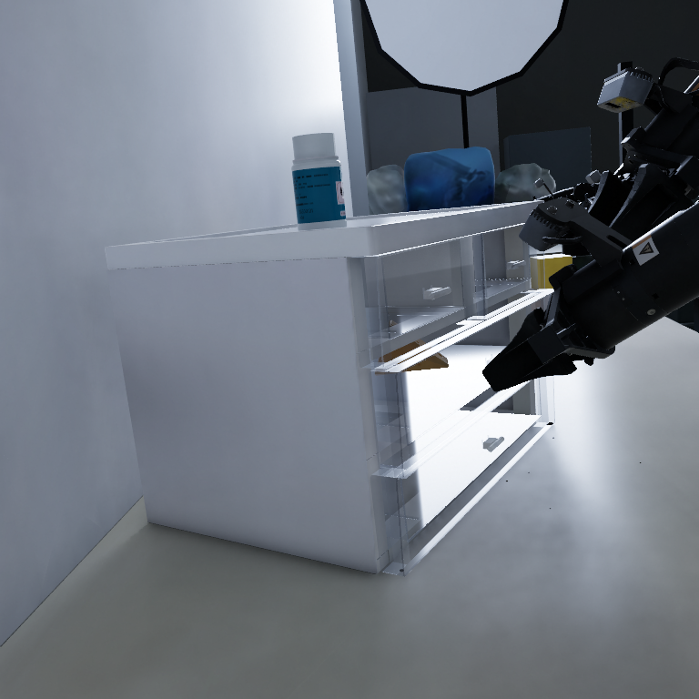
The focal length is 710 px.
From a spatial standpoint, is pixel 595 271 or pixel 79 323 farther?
pixel 79 323

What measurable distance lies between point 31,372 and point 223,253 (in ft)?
0.52

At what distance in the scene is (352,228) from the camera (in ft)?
1.43

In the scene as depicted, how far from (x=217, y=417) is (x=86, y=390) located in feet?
0.41

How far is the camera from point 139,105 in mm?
732

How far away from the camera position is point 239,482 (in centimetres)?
53.6

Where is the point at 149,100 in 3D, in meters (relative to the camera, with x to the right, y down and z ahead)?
(-0.214, -0.267, 0.761)

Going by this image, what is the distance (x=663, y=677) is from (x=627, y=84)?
0.46 metres

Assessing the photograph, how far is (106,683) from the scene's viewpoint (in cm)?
39.7

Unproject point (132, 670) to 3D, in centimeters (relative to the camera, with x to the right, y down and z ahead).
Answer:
(-12.4, 18.4, 40.7)

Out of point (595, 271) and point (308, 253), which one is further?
point (595, 271)

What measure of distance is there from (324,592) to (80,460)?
227 mm

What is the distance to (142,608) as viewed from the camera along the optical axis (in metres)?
0.47

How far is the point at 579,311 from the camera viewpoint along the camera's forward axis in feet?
1.70

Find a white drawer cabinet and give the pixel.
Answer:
[262, 448]

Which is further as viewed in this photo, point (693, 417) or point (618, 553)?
point (693, 417)

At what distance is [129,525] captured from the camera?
604 millimetres

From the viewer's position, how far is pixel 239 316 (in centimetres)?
49.9
